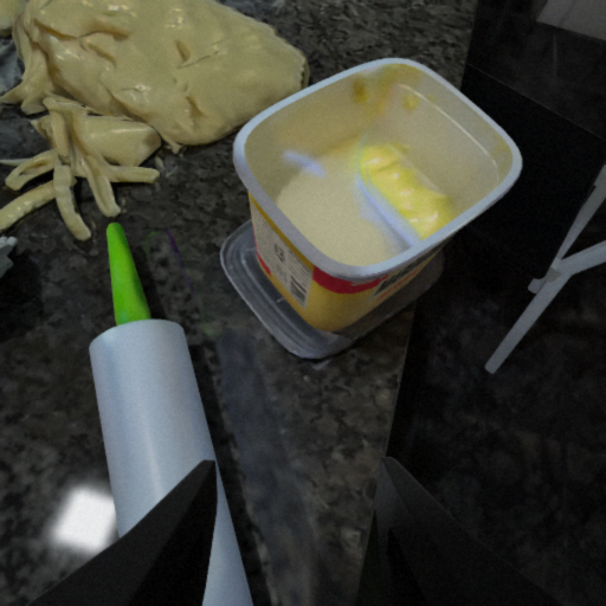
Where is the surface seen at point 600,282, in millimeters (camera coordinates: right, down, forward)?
(788, -55, 1223)

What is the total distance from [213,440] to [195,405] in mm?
38

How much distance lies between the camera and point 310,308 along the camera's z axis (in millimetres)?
261

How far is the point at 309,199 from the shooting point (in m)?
0.273

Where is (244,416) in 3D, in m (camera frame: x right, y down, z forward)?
(-0.033, 0.063, 0.258)

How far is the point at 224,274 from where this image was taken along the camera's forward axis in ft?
0.971

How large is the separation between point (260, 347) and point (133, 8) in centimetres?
25.8

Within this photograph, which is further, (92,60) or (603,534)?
(603,534)

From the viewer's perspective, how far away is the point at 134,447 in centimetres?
20.0

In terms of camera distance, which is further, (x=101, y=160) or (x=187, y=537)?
(x=101, y=160)

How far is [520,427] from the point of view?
39.93 inches

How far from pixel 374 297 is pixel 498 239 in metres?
0.560

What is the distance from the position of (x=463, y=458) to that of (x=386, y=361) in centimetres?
79.6

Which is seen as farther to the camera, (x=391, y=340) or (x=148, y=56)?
(x=148, y=56)

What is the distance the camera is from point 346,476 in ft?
0.821

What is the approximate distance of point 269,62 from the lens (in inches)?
13.43

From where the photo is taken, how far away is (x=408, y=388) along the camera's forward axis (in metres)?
1.022
